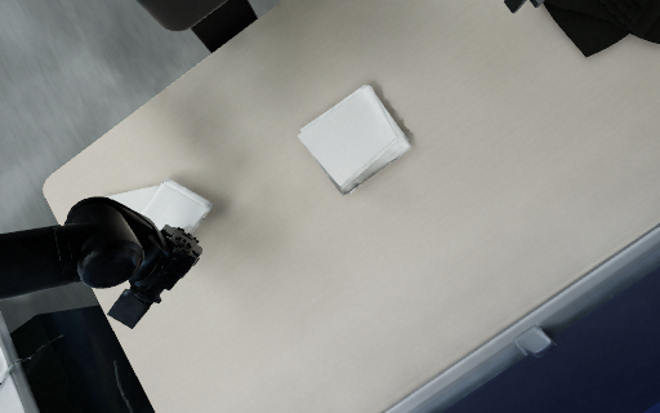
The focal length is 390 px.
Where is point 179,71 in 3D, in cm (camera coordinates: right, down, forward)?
(-68.9, -61.8, 179.8)

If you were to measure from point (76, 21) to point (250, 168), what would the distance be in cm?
168.8

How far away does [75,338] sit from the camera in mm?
1128

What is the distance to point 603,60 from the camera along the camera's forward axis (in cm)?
81.2

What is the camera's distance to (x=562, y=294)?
2.377ft

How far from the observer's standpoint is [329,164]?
2.646 feet

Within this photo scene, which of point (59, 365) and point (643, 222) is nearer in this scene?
point (643, 222)

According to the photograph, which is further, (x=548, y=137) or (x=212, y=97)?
(x=212, y=97)

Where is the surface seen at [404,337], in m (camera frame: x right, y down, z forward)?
(0.150, 0.265, 0.795)

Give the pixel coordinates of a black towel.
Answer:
[582,27]

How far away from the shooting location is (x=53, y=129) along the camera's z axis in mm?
1855

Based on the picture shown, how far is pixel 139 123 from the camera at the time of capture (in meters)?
0.951

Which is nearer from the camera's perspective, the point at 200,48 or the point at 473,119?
the point at 473,119

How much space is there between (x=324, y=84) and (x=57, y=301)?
5.291 ft

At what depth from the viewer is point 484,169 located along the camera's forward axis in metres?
0.817

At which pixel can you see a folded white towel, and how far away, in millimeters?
[357, 154], 804 millimeters

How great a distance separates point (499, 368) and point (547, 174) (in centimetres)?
39.2

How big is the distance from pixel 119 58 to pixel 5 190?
0.818 meters

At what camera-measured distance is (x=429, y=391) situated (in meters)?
0.727
